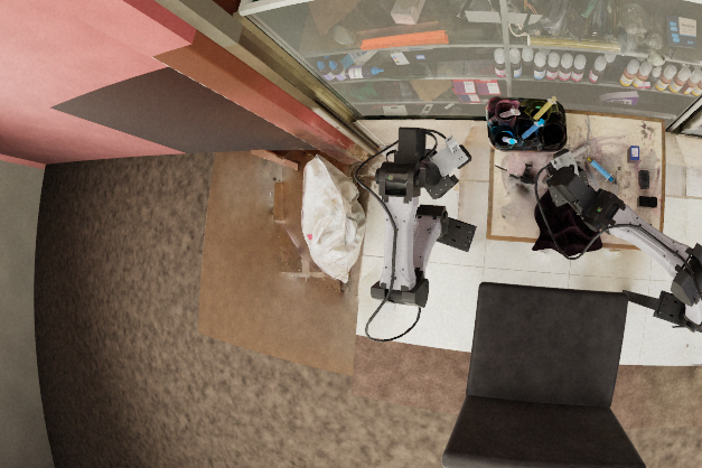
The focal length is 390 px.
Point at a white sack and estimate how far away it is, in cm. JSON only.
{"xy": [337, 223], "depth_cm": 166.0}
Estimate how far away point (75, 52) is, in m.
0.828
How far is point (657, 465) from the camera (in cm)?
139.8
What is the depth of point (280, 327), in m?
2.008
